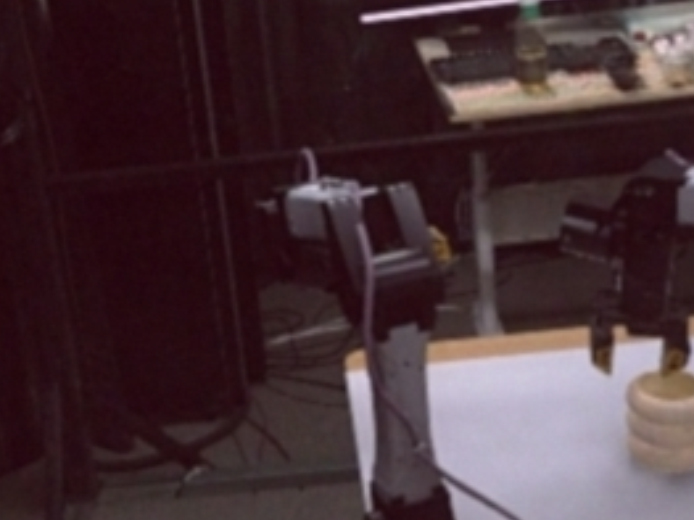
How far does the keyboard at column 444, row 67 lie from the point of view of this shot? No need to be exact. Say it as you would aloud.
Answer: three hundred five centimetres
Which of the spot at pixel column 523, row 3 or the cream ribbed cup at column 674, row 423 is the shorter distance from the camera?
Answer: the cream ribbed cup at column 674, row 423
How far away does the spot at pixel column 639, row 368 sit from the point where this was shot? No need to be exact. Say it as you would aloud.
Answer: two hundred one centimetres
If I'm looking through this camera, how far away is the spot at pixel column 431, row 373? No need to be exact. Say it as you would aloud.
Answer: two hundred four centimetres
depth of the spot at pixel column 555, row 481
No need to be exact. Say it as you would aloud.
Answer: one hundred seventy-six centimetres
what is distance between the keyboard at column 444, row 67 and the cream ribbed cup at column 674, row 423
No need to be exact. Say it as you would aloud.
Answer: one hundred forty-seven centimetres
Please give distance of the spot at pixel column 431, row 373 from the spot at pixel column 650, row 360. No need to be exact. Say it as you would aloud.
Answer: thirty-one centimetres
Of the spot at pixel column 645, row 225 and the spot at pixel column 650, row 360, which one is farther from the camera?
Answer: the spot at pixel column 650, row 360
